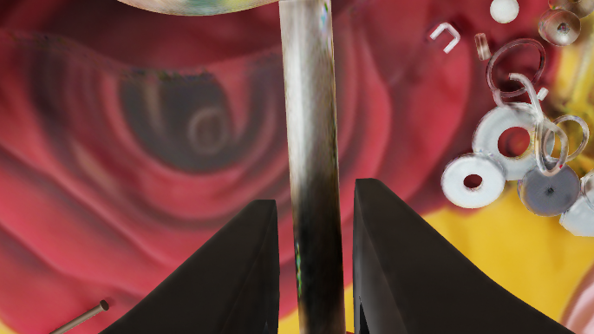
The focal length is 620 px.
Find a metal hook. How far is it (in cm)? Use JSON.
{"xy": [540, 95], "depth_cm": 20.5}
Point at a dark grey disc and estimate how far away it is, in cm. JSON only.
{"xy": [536, 193], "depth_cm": 21.6}
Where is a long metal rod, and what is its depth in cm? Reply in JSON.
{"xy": [323, 189], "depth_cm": 7.3}
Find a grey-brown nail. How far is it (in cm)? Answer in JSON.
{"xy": [88, 313], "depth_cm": 23.1}
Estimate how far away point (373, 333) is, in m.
0.051
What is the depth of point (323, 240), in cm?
7.4
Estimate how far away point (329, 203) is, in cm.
7.4
